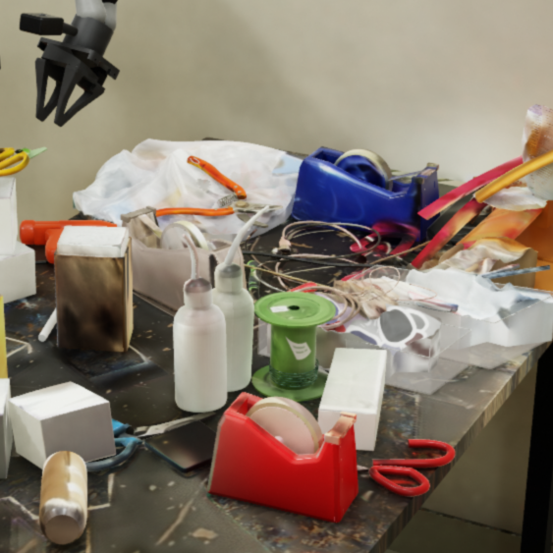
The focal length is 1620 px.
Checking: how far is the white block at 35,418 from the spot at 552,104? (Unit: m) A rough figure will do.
1.1 metres
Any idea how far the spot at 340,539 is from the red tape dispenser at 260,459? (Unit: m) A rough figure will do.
0.1 metres
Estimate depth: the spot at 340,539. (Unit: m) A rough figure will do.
1.6 metres
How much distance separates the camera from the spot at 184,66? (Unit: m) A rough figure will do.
2.8 metres
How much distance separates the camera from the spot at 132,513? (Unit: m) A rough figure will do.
1.7 metres
